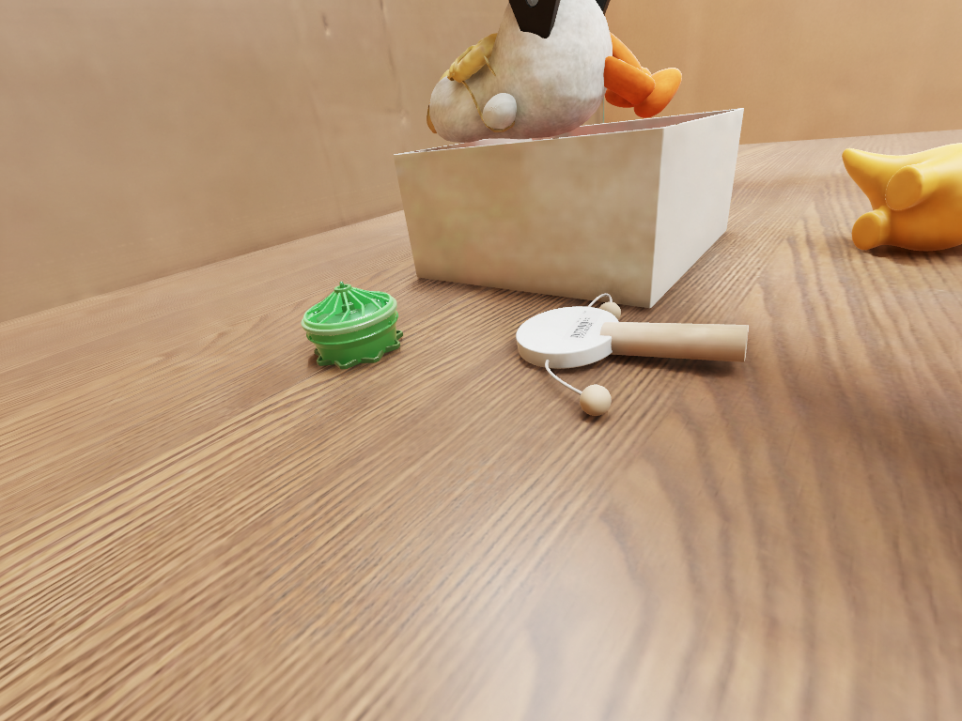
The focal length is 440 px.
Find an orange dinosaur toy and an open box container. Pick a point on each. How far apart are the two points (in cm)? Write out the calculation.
Orange dinosaur toy: pixel (909, 184), depth ≈ 25.2 cm
Open box container: pixel (610, 177), depth ≈ 23.0 cm
Gap in the image plane ≈ 17.8 cm
Depth gap = 25.2 − 23.0 = 2.2 cm
Total distance = √(gap in the image plane² + depth gap²) = √(17.8² + 2.2²) = 17.9 cm
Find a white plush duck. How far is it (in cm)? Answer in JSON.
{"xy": [511, 88], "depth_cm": 25.8}
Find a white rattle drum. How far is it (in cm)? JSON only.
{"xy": [572, 326], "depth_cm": 21.6}
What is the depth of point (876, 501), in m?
0.121
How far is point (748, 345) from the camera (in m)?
0.202
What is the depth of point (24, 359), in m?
0.300
